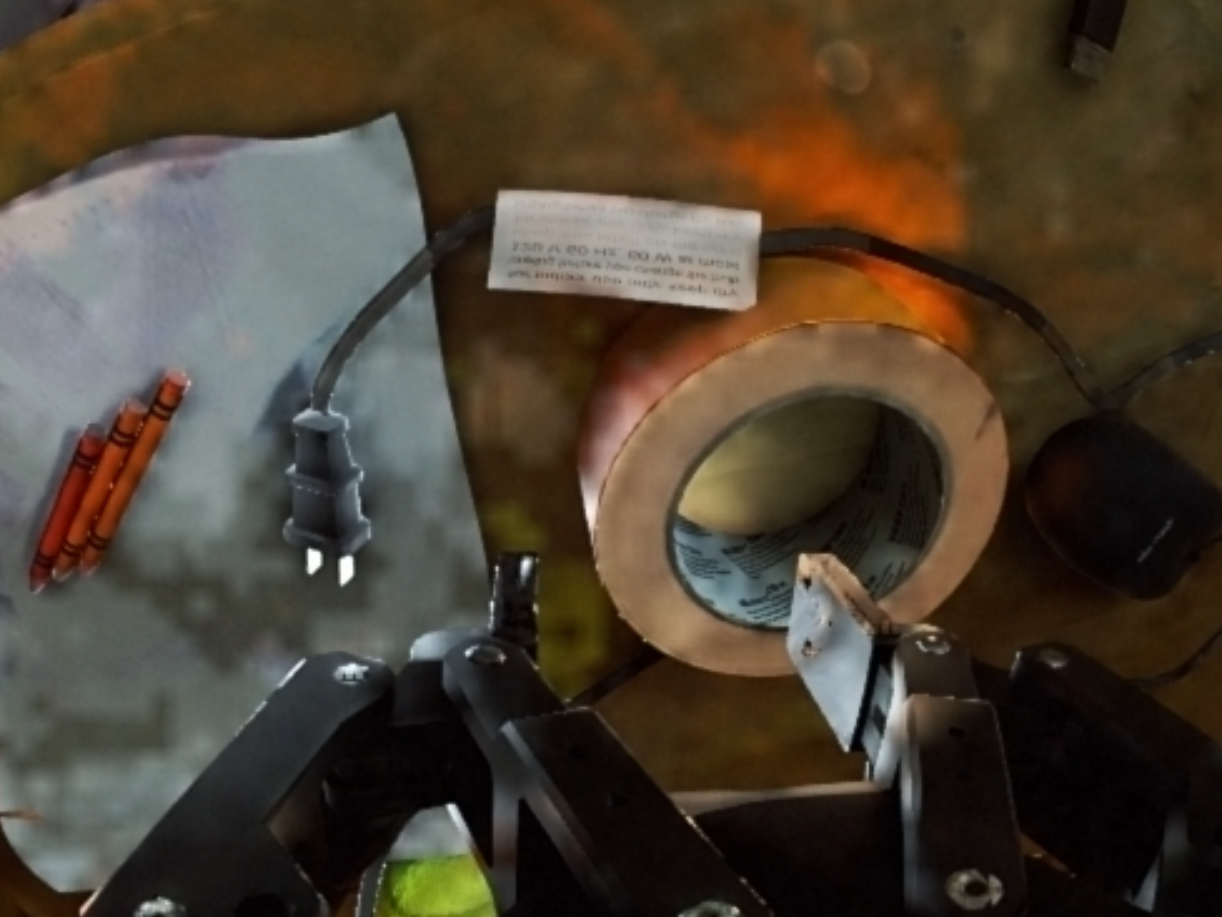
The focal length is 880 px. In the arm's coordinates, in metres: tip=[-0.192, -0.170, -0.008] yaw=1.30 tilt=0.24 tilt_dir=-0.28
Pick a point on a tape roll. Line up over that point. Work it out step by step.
Tape roll: at (664, 559)
Spot straight below the gripper: (631, 450)
Gap right in the picture ≈ 0.012 m
Gap up in the picture ≈ -0.034 m
Picture right, in the arm's axes = (cos(yaw), sin(yaw)) = (cos(1.30), sin(1.30)) = (0.267, 0.964)
Picture up, in the arm's axes = (-sin(yaw), cos(yaw)) = (-0.964, 0.267)
Move = gap right · picture right + gap up · picture up = 0.012 · (0.267, 0.964) + (-0.034) · (-0.964, 0.267) = (0.036, 0.002) m
Goal = tip + move = (-0.192, -0.170) + (0.036, 0.002) = (-0.156, -0.168) m
Length of the move = √(0.036² + 0.002²) = 0.036 m
Lined up before moving (within 0.02 m)? 0.036 ≥ 0.02, so no
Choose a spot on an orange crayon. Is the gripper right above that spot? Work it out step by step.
Orange crayon: at (83, 512)
Spot straight below the gripper: (631, 450)
Gap right in the picture ≈ -0.171 m
Gap up in the picture ≈ -0.051 m
Picture right, in the arm's axes = (cos(yaw), sin(yaw)) = (cos(1.30), sin(1.30)) = (0.267, 0.964)
Picture up, in the arm's axes = (-sin(yaw), cos(yaw)) = (-0.964, 0.267)
Move = gap right · picture right + gap up · picture up = -0.171 · (0.267, 0.964) + (-0.051) · (-0.964, 0.267) = (0.004, -0.178) m
Goal = tip + move = (-0.192, -0.170) + (0.004, -0.178) = (-0.188, -0.348) m
Length of the move = √(0.004² + (-0.178)²) = 0.178 m
Lined up (within 0.02 m)? 0.178 ≥ 0.02, so no
